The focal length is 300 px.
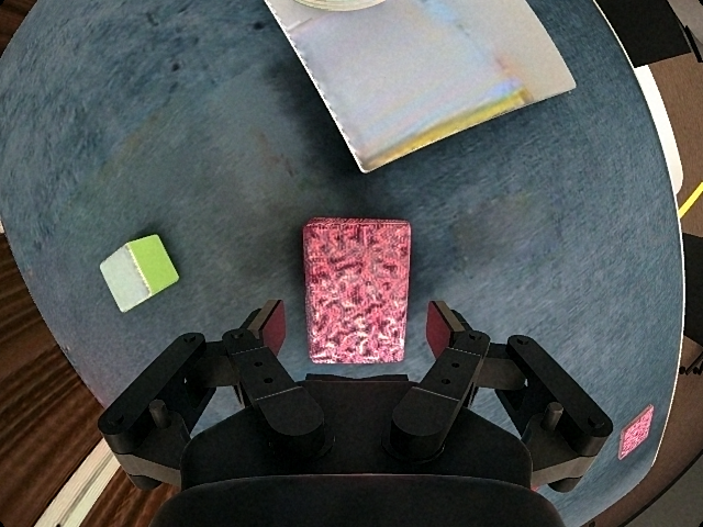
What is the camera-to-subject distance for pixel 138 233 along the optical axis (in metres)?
0.176

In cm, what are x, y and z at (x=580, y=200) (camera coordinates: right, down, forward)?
(16.2, -4.5, 16.7)

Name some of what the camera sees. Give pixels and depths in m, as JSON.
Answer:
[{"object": "white book", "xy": [425, 66], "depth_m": 0.130}]

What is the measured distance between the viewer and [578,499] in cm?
27.4

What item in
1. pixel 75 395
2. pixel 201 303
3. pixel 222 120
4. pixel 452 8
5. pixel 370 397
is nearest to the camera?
pixel 370 397

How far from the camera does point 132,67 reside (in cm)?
14.4

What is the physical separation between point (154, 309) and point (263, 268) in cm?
9.9

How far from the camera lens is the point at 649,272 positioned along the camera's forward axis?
0.179 m

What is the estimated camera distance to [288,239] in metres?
0.177

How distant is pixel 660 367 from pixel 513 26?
1.300 feet

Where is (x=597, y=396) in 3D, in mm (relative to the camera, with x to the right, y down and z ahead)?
(251, 136, 213)

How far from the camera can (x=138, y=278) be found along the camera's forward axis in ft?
0.483

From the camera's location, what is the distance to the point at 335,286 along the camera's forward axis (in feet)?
0.563

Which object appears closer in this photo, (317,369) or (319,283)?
(319,283)

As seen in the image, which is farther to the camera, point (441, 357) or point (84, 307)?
point (84, 307)

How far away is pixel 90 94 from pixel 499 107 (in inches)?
11.52

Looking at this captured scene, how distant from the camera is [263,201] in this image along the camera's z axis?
171 mm
